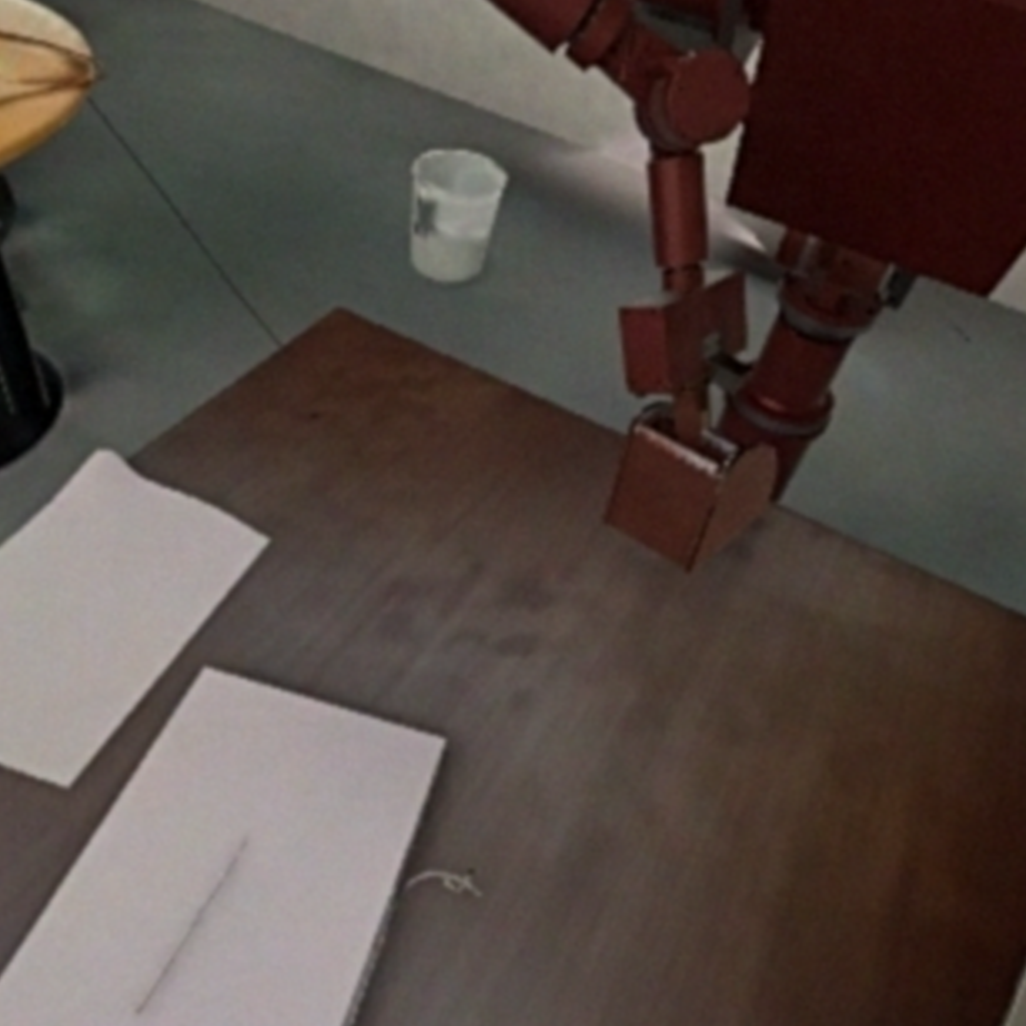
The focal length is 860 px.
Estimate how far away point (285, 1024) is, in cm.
55.4
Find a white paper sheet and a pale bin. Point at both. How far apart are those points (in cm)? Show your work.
White paper sheet: at (48, 653), depth ≈ 74.4 cm
Pale bin: at (449, 212), depth ≈ 241.1 cm
Offset in the image plane ≈ 108.7 cm
Depth offset = 241.1 - 74.4 = 166.7 cm
Distance = √(offset in the image plane² + depth offset²) = √(108.7² + 166.7²) = 199.0 cm
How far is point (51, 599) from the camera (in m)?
0.78
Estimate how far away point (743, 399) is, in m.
1.15
